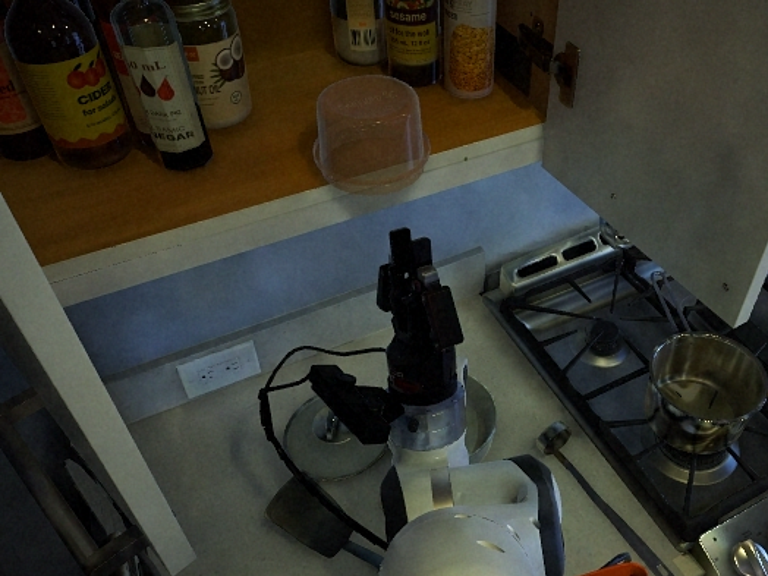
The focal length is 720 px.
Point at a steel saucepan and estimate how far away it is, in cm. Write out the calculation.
Location: (746, 390)
Opposite edges: (645, 411), (714, 332)
Apparent size = sqrt((714 - 645)^2 + (411 - 332)^2) = 105 px
True size: about 16.5 cm
Depth = focal length * true size / apparent size = 720 * 16.5 / 105 = 113.1 cm
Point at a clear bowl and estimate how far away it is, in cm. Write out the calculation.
Location: (371, 161)
Opposite edges: (371, 75), (371, 194)
Apparent size = 194 - 75 = 119 px
True size: about 12.0 cm
Depth = focal length * true size / apparent size = 720 * 12.0 / 119 = 72.6 cm
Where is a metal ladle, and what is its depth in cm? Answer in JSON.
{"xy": [559, 434], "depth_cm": 115.1}
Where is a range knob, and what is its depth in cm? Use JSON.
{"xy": [755, 557], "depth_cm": 97.5}
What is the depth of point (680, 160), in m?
0.64
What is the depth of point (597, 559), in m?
1.02
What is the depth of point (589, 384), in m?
1.28
